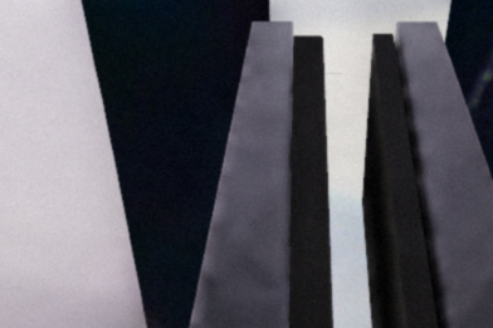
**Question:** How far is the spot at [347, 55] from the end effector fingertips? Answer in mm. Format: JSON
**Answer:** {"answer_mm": 17}

